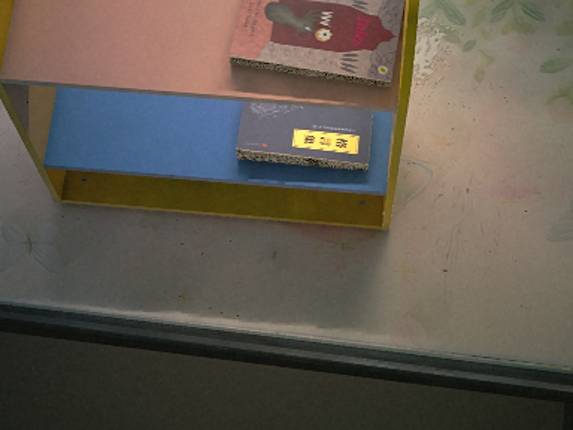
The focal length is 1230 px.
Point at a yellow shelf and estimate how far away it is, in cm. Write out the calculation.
Location: (173, 82)
Edge pixels: (8, 114), (407, 114)
Size in pixels = 407 - 8 = 399 px
Physical size ≈ 52.4 cm
Distance = focal length * physical size / size in pixels = 1230 * 52.4 / 399 = 161.5 cm
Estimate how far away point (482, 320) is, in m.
1.79
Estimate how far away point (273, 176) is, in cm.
173.3
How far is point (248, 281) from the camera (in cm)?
183.0
